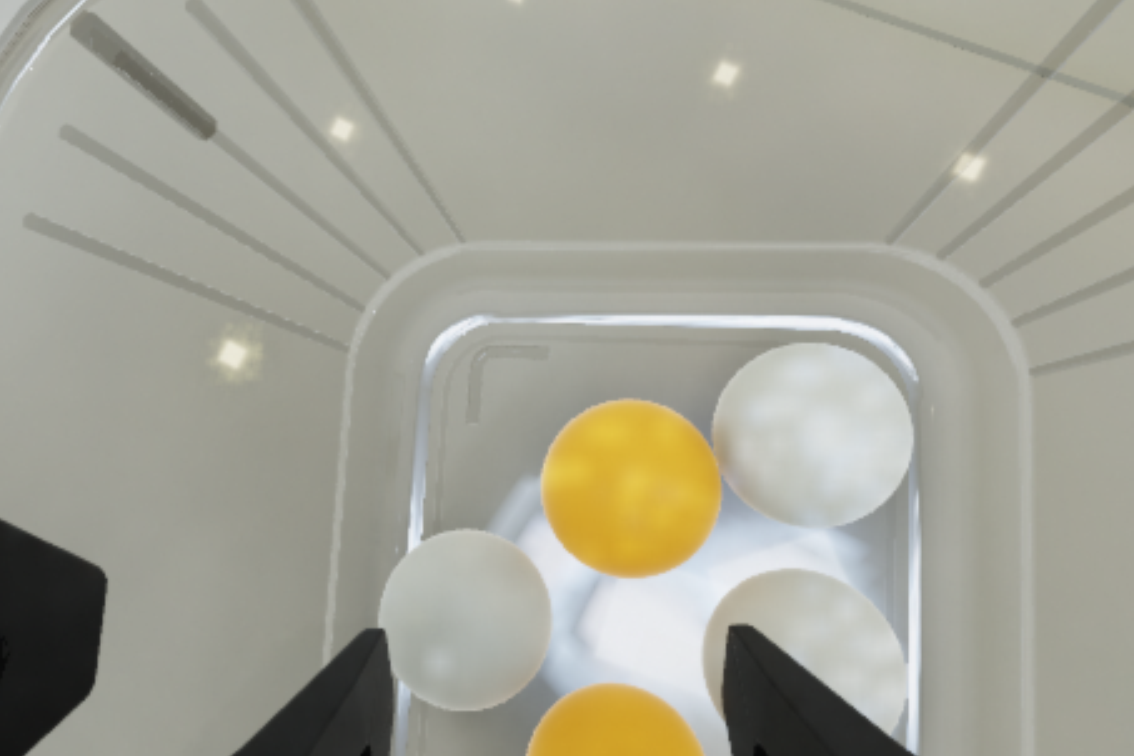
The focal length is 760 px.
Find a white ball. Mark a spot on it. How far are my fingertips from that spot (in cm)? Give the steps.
Where the fingertips would meet: pixel (555, 661), depth: about 10.6 cm
White ball: pixel (794, 416), depth: about 15.0 cm
Ahead = object depth - fingertip depth = 15.0 - 10.6 = 4.4 cm
Right of the fingertips: about 5.1 cm
Down from the fingertips: about -3.2 cm
Total distance = sqrt(ahead^2 + right^2 + down^2) = sqrt(4.4^2 + 5.1^2 + (-3.2)^2) = 7.5 cm
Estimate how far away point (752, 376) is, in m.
0.161
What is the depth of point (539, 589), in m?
0.171
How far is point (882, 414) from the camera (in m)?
0.149
